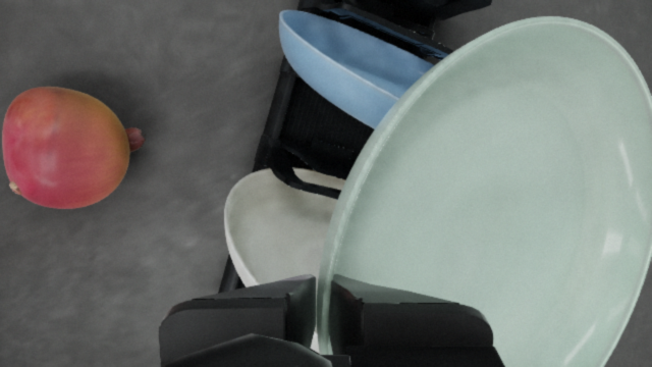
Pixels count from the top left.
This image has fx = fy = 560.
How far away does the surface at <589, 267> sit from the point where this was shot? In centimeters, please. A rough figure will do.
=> approximately 29 centimeters
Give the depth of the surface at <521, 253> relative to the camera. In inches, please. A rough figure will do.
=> approximately 10 inches
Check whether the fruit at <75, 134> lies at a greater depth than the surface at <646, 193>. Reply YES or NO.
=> YES
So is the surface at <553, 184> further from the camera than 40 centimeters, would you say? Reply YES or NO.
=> NO
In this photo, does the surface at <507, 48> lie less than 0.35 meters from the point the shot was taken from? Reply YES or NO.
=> YES
